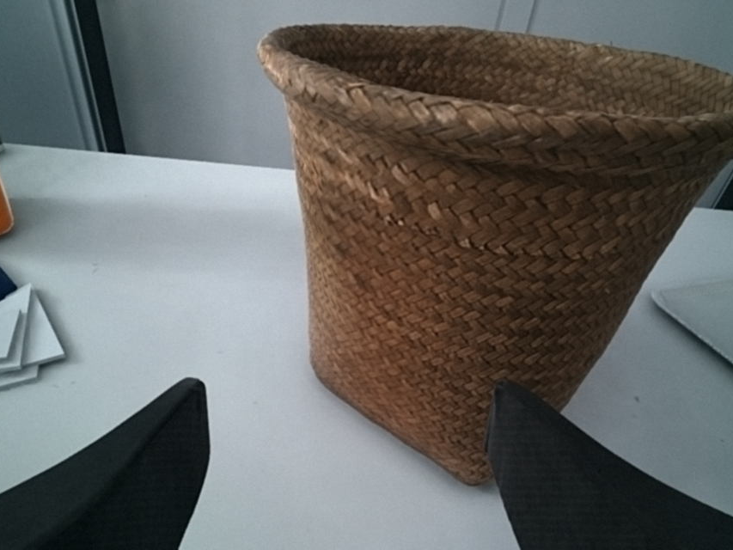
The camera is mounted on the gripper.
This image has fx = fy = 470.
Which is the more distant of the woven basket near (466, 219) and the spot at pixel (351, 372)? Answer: The spot at pixel (351, 372).
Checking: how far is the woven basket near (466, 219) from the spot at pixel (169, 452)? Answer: 140 mm.
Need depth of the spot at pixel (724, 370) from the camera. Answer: 425 mm.
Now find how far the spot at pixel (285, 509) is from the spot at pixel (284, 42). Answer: 266 mm.
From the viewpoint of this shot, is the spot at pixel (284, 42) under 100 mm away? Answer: No.
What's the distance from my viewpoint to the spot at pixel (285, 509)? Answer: 279 mm.
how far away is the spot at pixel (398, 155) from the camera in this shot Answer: 183 mm.
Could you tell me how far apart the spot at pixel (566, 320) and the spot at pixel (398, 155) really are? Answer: 113 mm.
